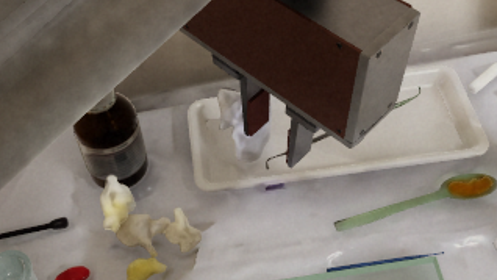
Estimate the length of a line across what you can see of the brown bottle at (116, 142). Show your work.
True span ≈ 5.3 cm
Edges: (81, 155), (142, 133)
Apparent span = √((142 - 81)² + (155 - 133)²) = 65 px
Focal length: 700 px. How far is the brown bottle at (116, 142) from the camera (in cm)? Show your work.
Distance from the camera = focal length · true span / apparent span = 700 · 5.3 / 65 = 57.1 cm
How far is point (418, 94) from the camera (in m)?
0.619
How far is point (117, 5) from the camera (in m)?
0.209
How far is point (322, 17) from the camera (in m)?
0.374
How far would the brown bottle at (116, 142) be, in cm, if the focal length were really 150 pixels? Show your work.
Distance from the camera = focal length · true span / apparent span = 150 · 5.3 / 65 = 12.2 cm
